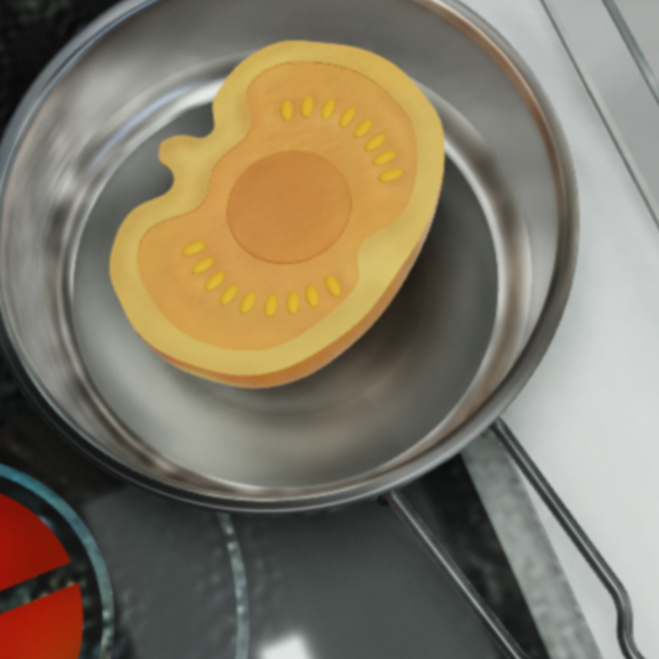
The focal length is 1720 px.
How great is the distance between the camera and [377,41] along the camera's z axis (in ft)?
1.00

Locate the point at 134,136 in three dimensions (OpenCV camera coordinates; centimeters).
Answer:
(-3.5, -3.5, 31.4)

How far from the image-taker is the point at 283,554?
29.3 cm

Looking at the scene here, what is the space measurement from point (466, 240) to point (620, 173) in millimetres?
32

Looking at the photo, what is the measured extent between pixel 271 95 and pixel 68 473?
75 millimetres

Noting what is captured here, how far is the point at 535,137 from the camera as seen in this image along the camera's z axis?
11.23 inches

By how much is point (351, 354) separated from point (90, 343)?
0.150 ft

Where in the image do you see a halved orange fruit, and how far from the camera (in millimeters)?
[346, 228], 273 millimeters

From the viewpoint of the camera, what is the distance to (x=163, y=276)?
274 mm

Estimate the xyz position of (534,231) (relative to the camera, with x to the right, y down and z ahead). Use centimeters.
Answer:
(3.5, -1.7, 29.5)

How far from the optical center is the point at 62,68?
0.943ft

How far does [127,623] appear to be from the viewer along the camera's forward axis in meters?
0.29

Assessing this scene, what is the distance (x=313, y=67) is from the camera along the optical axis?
0.28 m

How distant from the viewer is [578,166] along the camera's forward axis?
31.5 cm

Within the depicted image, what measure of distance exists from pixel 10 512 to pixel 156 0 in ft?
0.30
